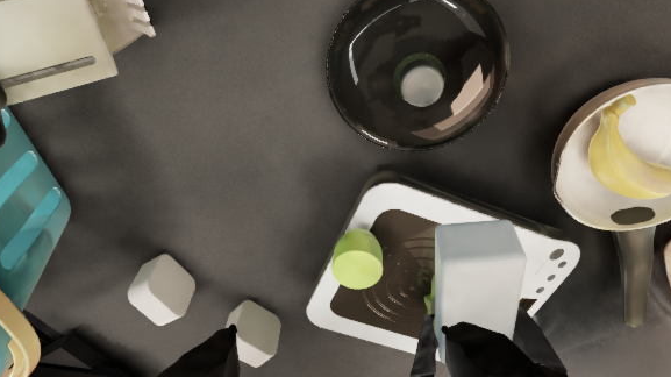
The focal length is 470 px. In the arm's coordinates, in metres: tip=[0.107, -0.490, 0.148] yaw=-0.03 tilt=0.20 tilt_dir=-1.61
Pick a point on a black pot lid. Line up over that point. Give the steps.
Black pot lid: at (425, 70)
Going straight down, the gripper lands at: (351, 85)
Offset right in the image: about 0.043 m
Offset up in the image: about 0.015 m
Image right, in the arm's axes = (cos(yaw), sin(yaw)) = (cos(-0.03), sin(-0.03)) = (1.000, -0.030)
Image up, in the arm's axes = (-sin(yaw), cos(yaw)) = (0.030, 1.000)
Move = offset right * image right + offset up * image up = 0.043 * (1.000, -0.030) + 0.015 * (0.030, 1.000) = (0.043, 0.014) m
Goal = tip + move = (0.107, -0.490) + (0.043, 0.014) = (0.150, -0.476) m
Distance to move = sqrt(0.043^2 + 0.014^2) = 0.045 m
Already lined up (within 0.02 m)? 0.045 >= 0.02, so no
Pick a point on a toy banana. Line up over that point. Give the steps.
Toy banana: at (628, 172)
Going straight down, the gripper lands at: (351, 85)
Offset right in the image: about 0.181 m
Offset up in the image: about -0.055 m
Image right, in the arm's axes = (cos(yaw), sin(yaw)) = (cos(-0.03), sin(-0.03)) = (1.000, -0.030)
Image up, in the arm's axes = (-sin(yaw), cos(yaw)) = (0.030, 1.000)
Move = offset right * image right + offset up * image up = 0.181 * (1.000, -0.030) + (-0.055) * (0.030, 1.000) = (0.179, -0.060) m
Goal = tip + move = (0.107, -0.490) + (0.179, -0.060) = (0.286, -0.550) m
Distance to move = sqrt(0.179^2 + (-0.060)^2) = 0.189 m
Already lined up (within 0.02 m)? 0.189 >= 0.02, so no
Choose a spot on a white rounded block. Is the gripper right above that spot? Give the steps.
White rounded block: at (154, 292)
Going straight down, the gripper lands at: (351, 85)
Offset right in the image: about -0.147 m
Offset up in the image: about -0.155 m
Image right, in the arm's axes = (cos(yaw), sin(yaw)) = (cos(-0.03), sin(-0.03)) = (1.000, -0.030)
Image up, in the arm's axes = (-sin(yaw), cos(yaw)) = (0.030, 1.000)
Move = offset right * image right + offset up * image up = -0.147 * (1.000, -0.030) + (-0.155) * (0.030, 1.000) = (-0.152, -0.151) m
Goal = tip + move = (0.107, -0.490) + (-0.152, -0.151) = (-0.045, -0.641) m
Distance to move = sqrt((-0.152)^2 + (-0.151)^2) = 0.214 m
Lined up (within 0.02 m)? 0.214 >= 0.02, so no
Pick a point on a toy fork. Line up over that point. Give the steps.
Toy fork: at (112, 6)
Going straight down, the gripper lands at: (351, 85)
Offset right in the image: about -0.109 m
Offset up in the image: about 0.058 m
Image right, in the arm's axes = (cos(yaw), sin(yaw)) = (cos(-0.03), sin(-0.03)) = (1.000, -0.030)
Image up, in the arm's axes = (-sin(yaw), cos(yaw)) = (0.030, 1.000)
Move = offset right * image right + offset up * image up = -0.109 * (1.000, -0.030) + 0.058 * (0.030, 1.000) = (-0.107, 0.061) m
Goal = tip + move = (0.107, -0.490) + (-0.107, 0.061) = (0.000, -0.429) m
Distance to move = sqrt((-0.107)^2 + 0.061^2) = 0.123 m
Already lined up (within 0.02 m)? 0.123 >= 0.02, so no
